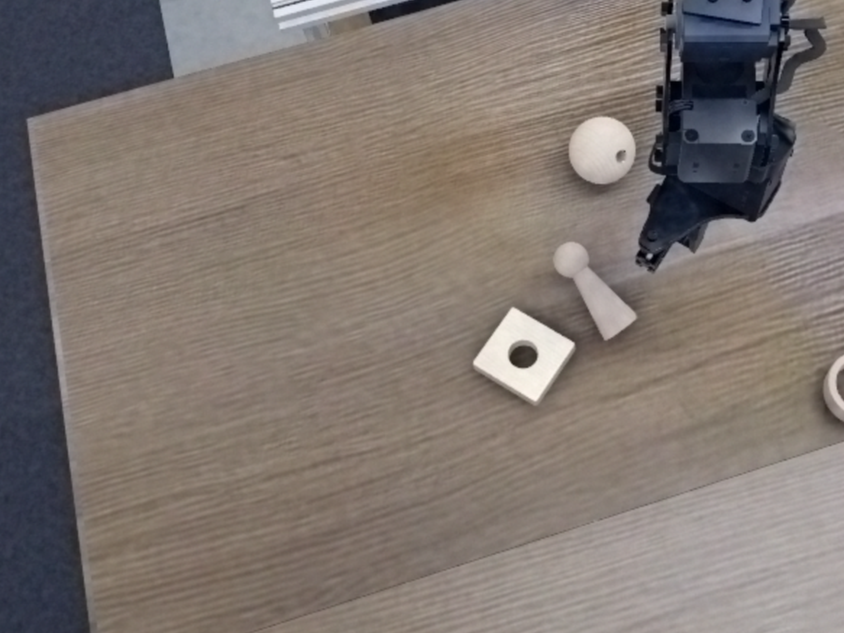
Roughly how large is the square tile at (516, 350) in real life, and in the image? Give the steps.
Actual size ≈ 4.5 cm
Opposite edges: (492, 336), (557, 376)
Apparent size = √((557 - 492)² + (376 - 336)²) = 76 px
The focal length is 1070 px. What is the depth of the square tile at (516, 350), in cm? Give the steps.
Distance = focal length × actual size / apparent size = 1070 × 4.5 / 76 = 63.4 cm
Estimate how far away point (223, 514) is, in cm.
60.4
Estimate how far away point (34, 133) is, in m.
0.708
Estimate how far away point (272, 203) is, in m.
0.678
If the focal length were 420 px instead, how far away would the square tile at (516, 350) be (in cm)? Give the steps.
Distance = focal length × actual size / apparent size = 420 × 4.5 / 76 = 24.9 cm
